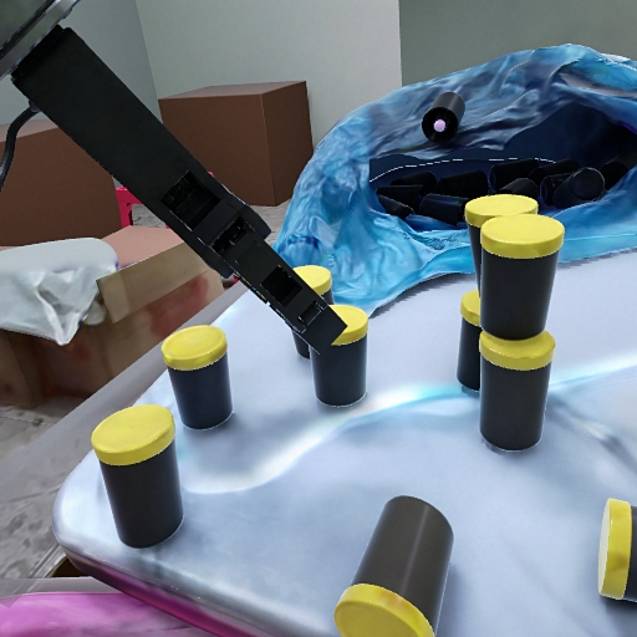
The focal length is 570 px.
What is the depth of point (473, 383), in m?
0.300
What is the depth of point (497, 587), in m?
0.204
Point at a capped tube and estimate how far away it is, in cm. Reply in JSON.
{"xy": [505, 380], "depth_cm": 24.8}
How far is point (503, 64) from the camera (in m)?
0.581
